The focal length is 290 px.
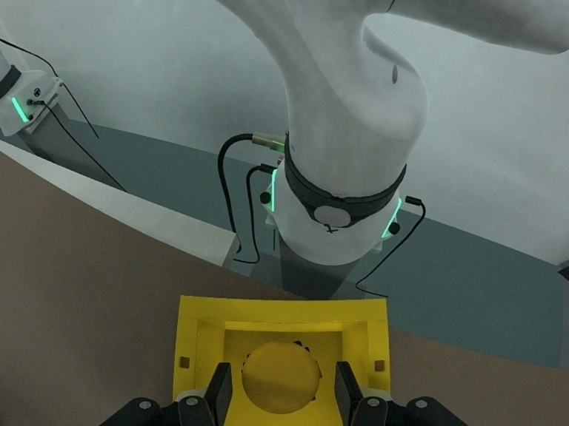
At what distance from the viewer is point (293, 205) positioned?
0.999 ft

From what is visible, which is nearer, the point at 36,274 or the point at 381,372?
the point at 381,372

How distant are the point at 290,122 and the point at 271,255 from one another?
82.1 cm

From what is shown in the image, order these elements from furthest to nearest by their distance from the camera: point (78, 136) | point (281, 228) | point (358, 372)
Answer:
1. point (78, 136)
2. point (281, 228)
3. point (358, 372)

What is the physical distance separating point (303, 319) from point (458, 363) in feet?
0.53

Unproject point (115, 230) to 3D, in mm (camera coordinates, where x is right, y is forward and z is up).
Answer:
(-163, 244, -17)

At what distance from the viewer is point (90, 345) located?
19.4 cm

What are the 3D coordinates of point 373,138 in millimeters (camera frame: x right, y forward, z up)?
(56, 171, 47)

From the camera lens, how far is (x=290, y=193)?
297 millimetres

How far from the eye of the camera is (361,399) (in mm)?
99

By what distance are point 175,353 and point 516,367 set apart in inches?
11.10

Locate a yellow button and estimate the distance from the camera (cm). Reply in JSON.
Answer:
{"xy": [278, 373], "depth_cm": 12.8}

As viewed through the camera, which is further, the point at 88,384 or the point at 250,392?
the point at 88,384

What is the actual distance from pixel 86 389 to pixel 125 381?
1.75 inches

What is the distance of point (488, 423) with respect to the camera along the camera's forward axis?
157mm

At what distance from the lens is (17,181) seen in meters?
0.28

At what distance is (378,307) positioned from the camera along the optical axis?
0.14 meters

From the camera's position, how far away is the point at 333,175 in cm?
21.6
